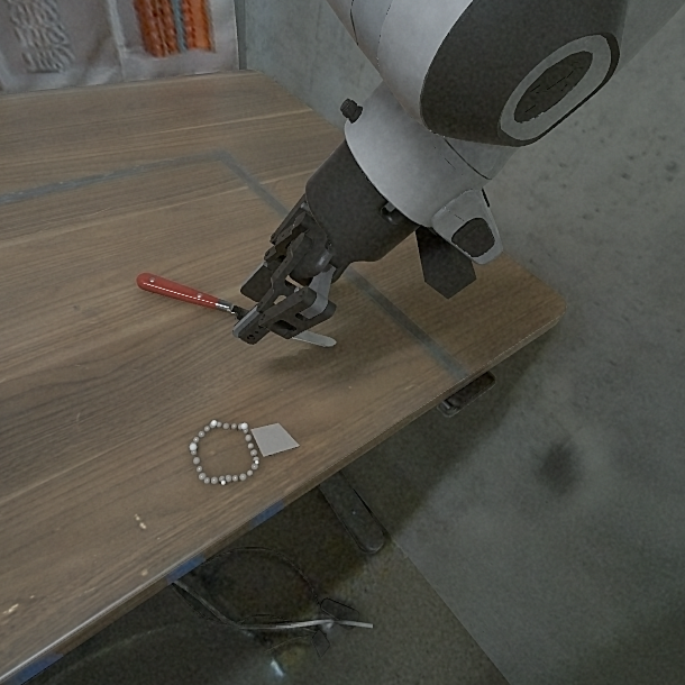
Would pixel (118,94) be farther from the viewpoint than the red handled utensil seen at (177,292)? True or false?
true
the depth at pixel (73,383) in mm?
I'd say 418 millimetres.
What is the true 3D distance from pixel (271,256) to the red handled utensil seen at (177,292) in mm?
That's roughly 147 millimetres.
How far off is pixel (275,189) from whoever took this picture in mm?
Its depth is about 669 millimetres.
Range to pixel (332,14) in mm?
Estimated at 737 millimetres.
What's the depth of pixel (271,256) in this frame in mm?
395 millimetres.
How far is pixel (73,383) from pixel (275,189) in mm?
Just about 378 millimetres.
